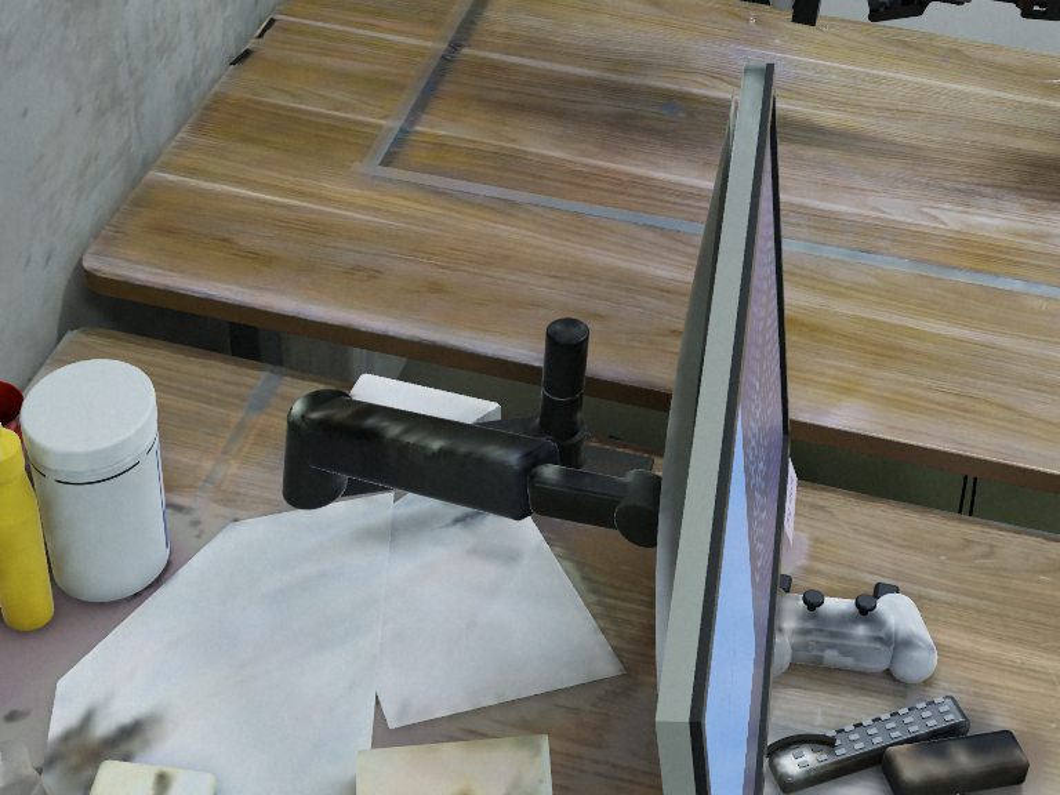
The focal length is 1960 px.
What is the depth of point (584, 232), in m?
1.999
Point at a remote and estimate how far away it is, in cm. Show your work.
Pixel: (806, 759)
Edge pixels: (862, 722), (876, 765)
Span in the image = √((876 − 862)² + (765 − 722)²) = 45 px
Actual span ≈ 3.6 cm
Depth = focal length × actual span / span in the image = 1960 × 3.6 / 45 = 156.8 cm
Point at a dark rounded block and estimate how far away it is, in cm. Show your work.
Pixel: (941, 759)
Edge pixels: (884, 776), (1025, 755)
Span in the image = √((1025 − 884)² + (776 − 755)²) = 143 px
Actual span ≈ 11.1 cm
Depth = focal length × actual span / span in the image = 1960 × 11.1 / 143 = 152.1 cm
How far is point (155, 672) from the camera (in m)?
1.610
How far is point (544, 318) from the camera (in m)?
1.891
